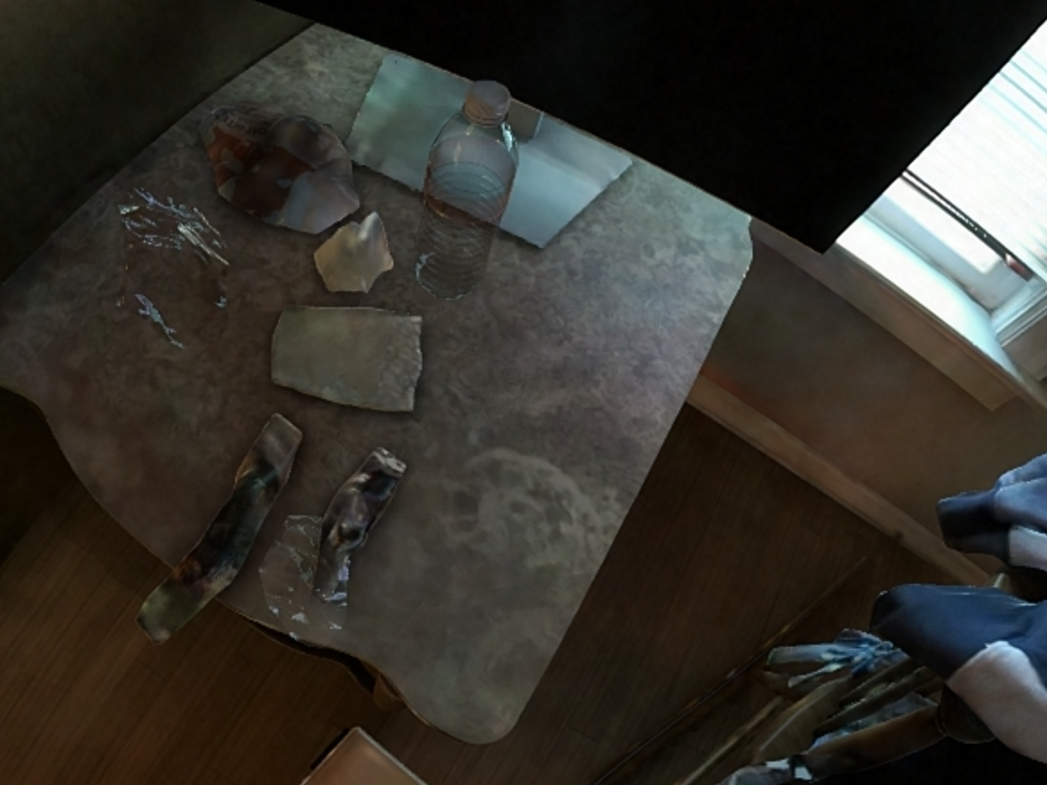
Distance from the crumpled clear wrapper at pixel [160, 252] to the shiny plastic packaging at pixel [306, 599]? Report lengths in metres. 0.267
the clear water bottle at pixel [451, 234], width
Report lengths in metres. 0.058
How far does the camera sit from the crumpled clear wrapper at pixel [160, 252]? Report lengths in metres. 0.450
